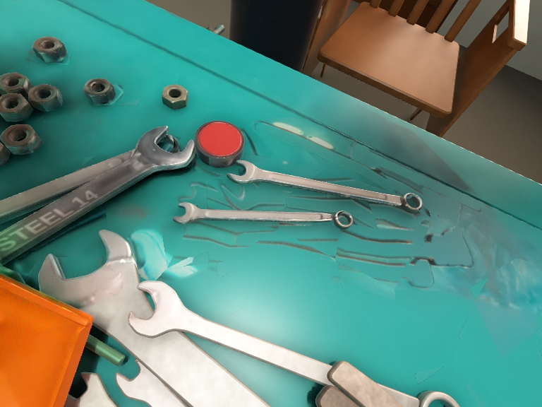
Question: Check: the open-ended spanner located at [163, 299] nearer than 6.1 cm to camera?
Answer: no

Question: Check: the smallest combination spanner located at [210, 214] nearer than 10 cm to camera?
Answer: no

Question: Check: the spot at [298, 405] nearer than 36 cm to camera?
Answer: yes

Question: Check: the spot at [37, 329] nearer than 8 cm to camera?
Answer: no

Question: Check: the small hex nut located at [171, 104] nearer than 15 cm to camera?
Answer: no

Question: Check: the brown chair located at [437, 85] nearer than 50 cm to camera?
Answer: no

